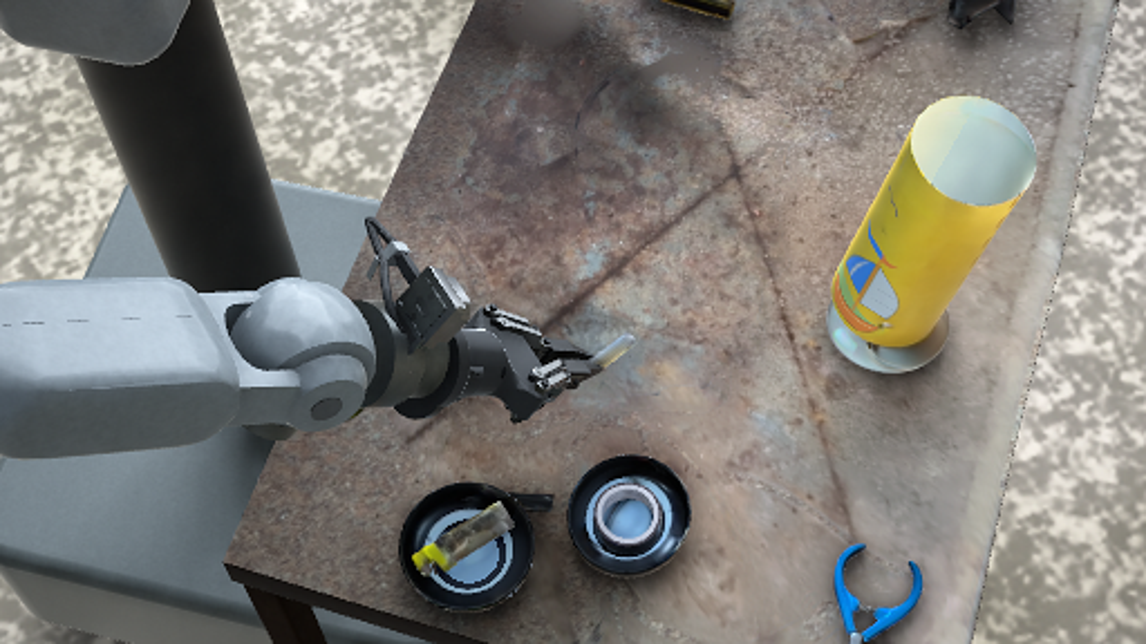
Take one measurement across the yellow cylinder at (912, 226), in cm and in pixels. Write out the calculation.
Actual span ≈ 9.1 cm
Opposite edges: (871, 204), (977, 260)
Span in the image = √((977 - 871)² + (260 - 204)²) = 120 px
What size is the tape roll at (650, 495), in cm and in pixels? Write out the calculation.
Actual span ≈ 5.7 cm
Opposite edges: (627, 483), (627, 553)
Span in the image = 553 - 483 = 70 px
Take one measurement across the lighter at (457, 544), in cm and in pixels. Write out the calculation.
Actual span ≈ 8.1 cm
Opposite edges: (420, 569), (506, 512)
Span in the image = √((506 - 420)² + (569 - 512)²) = 103 px
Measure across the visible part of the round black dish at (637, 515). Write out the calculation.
Actual span ≈ 9.8 cm
Opposite edges: (566, 515), (691, 515)
Span in the image = 691 - 566 = 125 px
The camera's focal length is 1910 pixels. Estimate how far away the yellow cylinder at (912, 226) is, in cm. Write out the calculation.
Depth = focal length · actual span / span in the image = 1910 · 9.1 / 120 = 144.8 cm
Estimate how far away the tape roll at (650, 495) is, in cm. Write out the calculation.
Depth = focal length · actual span / span in the image = 1910 · 5.7 / 70 = 155.5 cm
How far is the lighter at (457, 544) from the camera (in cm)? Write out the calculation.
Depth = focal length · actual span / span in the image = 1910 · 8.1 / 103 = 150.2 cm
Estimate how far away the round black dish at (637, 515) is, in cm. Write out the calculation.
Depth = focal length · actual span / span in the image = 1910 · 9.8 / 125 = 149.7 cm
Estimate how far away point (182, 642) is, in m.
2.228
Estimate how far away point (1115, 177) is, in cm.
264.0
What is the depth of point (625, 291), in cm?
161.7
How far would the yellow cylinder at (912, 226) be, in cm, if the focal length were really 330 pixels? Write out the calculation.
Depth = focal length · actual span / span in the image = 330 · 9.1 / 120 = 25.0 cm
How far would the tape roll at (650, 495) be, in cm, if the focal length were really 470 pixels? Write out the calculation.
Depth = focal length · actual span / span in the image = 470 · 5.7 / 70 = 38.3 cm
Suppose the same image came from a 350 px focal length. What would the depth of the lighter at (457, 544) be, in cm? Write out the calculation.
Depth = focal length · actual span / span in the image = 350 · 8.1 / 103 = 27.5 cm
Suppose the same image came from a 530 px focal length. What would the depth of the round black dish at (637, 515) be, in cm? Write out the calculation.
Depth = focal length · actual span / span in the image = 530 · 9.8 / 125 = 41.6 cm
